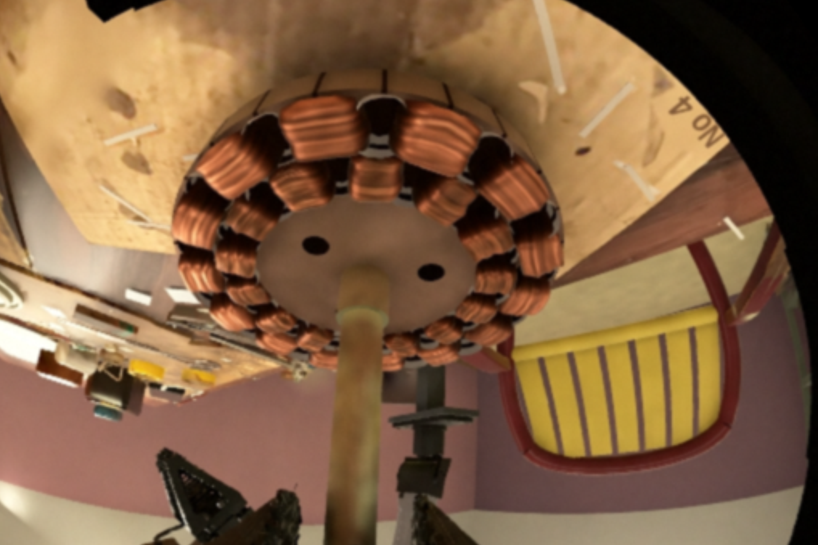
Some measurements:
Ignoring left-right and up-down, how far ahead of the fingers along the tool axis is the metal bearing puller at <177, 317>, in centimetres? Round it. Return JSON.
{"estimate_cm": 16}
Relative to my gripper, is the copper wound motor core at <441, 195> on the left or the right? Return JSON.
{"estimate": "right"}
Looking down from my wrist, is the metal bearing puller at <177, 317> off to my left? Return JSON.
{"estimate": true}
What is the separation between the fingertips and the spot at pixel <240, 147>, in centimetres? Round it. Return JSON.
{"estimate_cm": 10}
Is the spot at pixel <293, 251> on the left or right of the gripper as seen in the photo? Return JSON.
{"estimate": "left"}
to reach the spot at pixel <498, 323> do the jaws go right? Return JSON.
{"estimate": true}
